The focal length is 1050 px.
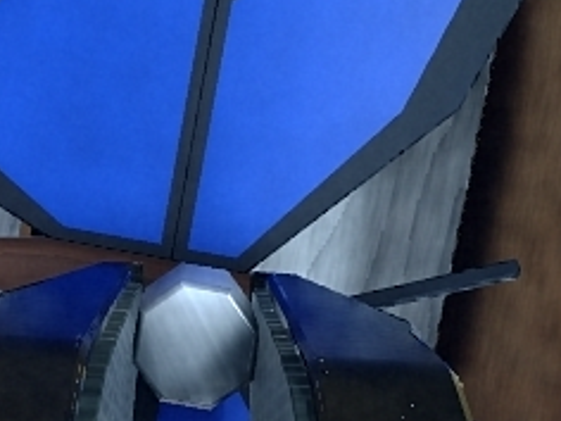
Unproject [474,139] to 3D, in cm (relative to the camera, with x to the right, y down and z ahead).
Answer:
(2.5, -0.9, 14.4)

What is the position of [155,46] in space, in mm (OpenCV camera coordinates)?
(-11, -15, 94)

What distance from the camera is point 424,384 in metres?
0.054

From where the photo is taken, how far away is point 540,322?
122 millimetres

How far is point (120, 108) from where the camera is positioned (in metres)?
0.094

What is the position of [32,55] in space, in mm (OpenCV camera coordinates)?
(-22, -14, 93)

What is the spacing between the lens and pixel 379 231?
5.65 inches

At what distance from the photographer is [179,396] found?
0.075 metres

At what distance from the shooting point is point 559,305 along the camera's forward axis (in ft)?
0.385

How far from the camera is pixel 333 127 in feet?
0.312

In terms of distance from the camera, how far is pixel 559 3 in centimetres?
13.4

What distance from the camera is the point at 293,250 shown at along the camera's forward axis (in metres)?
0.143
